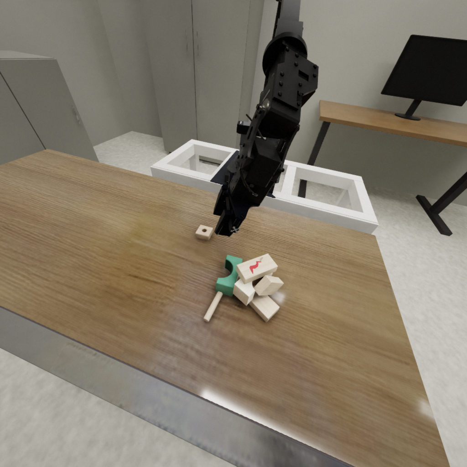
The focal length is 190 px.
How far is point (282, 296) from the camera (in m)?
0.315
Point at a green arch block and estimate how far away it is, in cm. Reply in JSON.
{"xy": [224, 283], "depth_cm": 28.9}
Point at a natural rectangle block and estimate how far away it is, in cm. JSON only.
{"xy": [265, 262], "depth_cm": 29.0}
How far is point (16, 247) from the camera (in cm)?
33.4
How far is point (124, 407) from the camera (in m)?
0.202
